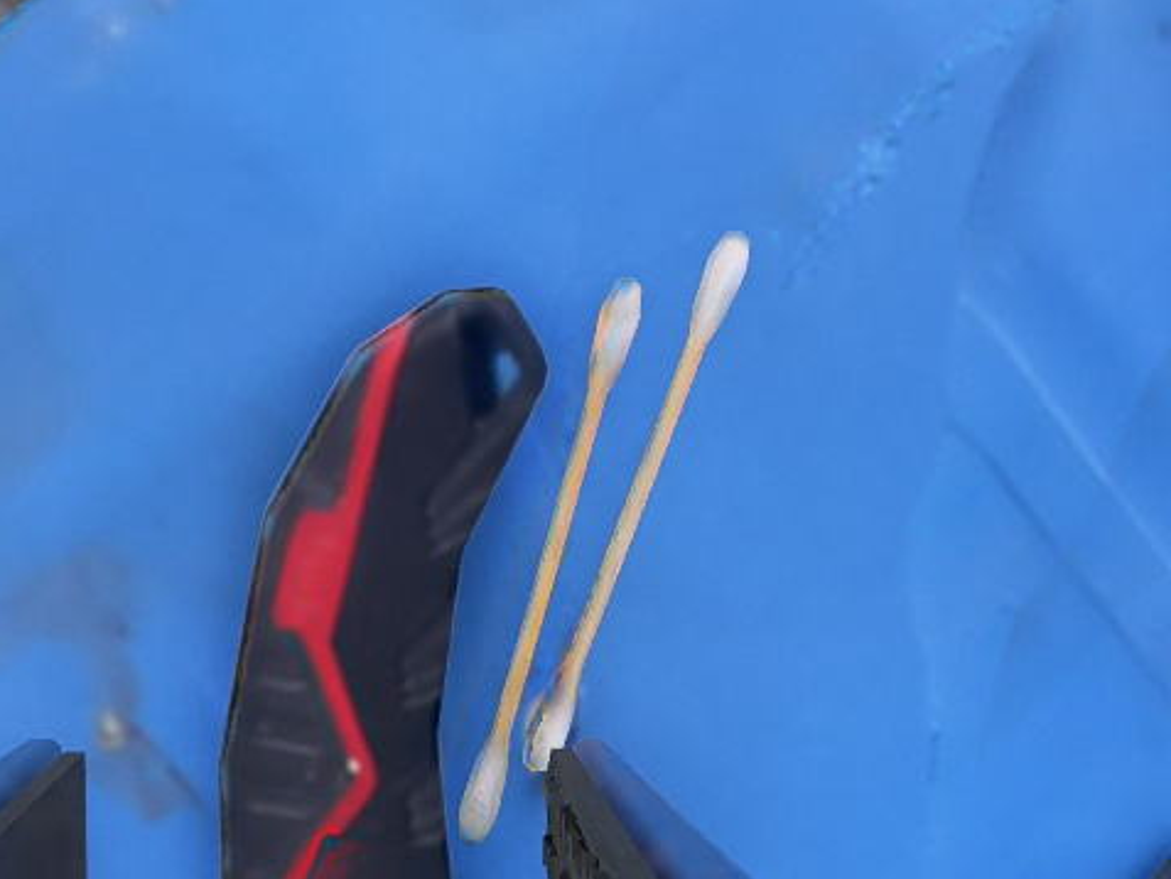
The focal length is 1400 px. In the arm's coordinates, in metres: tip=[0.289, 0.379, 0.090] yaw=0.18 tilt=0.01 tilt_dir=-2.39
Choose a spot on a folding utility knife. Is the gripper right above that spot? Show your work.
Folding utility knife: pixel (411, 403)
Where the gripper would land: (324, 831)
Gap right in the image ≈ 0.009 m
Gap up in the image ≈ 0.046 m
Image right, in the arm's axes = (cos(yaw), sin(yaw)) = (cos(0.18), sin(0.18)) = (0.984, 0.179)
Image up, in the arm's axes = (-sin(yaw), cos(yaw)) = (-0.179, 0.984)
Move = gap right × image right + gap up × image up = 0.009 × (0.984, 0.179) + 0.046 × (-0.179, 0.984) = (0.001, 0.047) m
New position = tip + move = (0.289, 0.379) + (0.001, 0.047) = (0.290, 0.426) m
Length of the move = √(0.001² + 0.047²) = 0.047 m
Lined up (within 0.02 m)? 0.047 ≥ 0.02, so no
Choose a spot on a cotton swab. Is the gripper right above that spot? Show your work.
Cotton swab: pixel (492, 782)
Where the gripper would land: (324, 831)
Gap right in the image ≈ 0.019 m
Gap up in the image ≈ 0.001 m
Image right, in the arm's axes = (cos(yaw), sin(yaw)) = (cos(0.18), sin(0.18)) = (0.984, 0.179)
Image up, in the arm's axes = (-sin(yaw), cos(yaw)) = (-0.179, 0.984)
Move = gap right × image right + gap up × image up = 0.019 × (0.984, 0.179) + 0.001 × (-0.179, 0.984) = (0.019, 0.004) m
New position = tip + move = (0.289, 0.379) + (0.019, 0.004) = (0.308, 0.383) m
Length of the move = √(0.019² + 0.004²) = 0.019 m
Lined up (within 0.02 m)? 0.019 < 0.02, so yes
